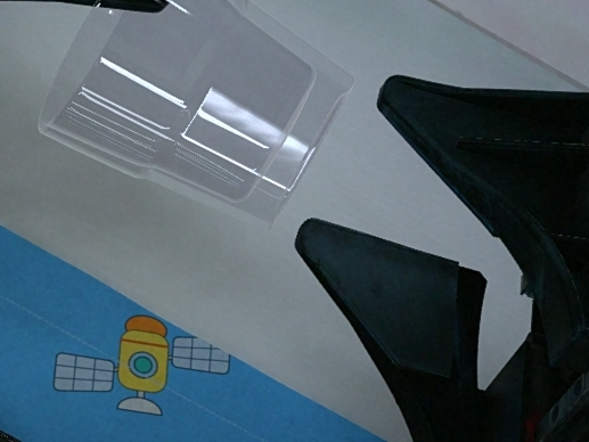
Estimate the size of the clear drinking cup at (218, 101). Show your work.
Actual span ≈ 9.3 cm
Edges: (82, 24), (314, 156)
Span in the image = sqrt((314 - 82)^2 + (156 - 24)^2) = 267 px
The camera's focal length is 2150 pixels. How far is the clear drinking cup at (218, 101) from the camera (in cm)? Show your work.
Depth = focal length * actual span / span in the image = 2150 * 9.3 / 267 = 74.9 cm
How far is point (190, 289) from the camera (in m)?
0.933
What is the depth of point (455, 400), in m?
0.803
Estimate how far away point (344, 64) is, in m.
1.034
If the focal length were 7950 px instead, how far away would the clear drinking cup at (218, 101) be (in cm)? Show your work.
Depth = focal length * actual span / span in the image = 7950 * 9.3 / 267 = 276.9 cm
